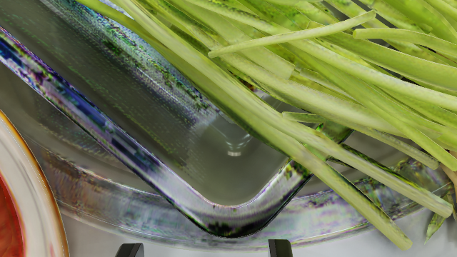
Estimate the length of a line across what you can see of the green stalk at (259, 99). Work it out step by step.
Actual size ~ 16.4 cm
Edges: (131, 16), (433, 212)
Apparent size = sqrt((433 - 131)**2 + (212 - 16)**2) = 360 px
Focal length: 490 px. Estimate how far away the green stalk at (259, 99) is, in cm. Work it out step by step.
Distance from the camera = focal length * actual size / apparent size = 490 * 16.4 / 360 = 22.3 cm
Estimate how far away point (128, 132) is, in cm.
23.0
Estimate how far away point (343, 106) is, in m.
0.197
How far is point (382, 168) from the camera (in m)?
0.226
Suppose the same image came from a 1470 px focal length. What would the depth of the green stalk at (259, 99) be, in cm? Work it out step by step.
Distance from the camera = focal length * actual size / apparent size = 1470 * 16.4 / 360 = 67.0 cm
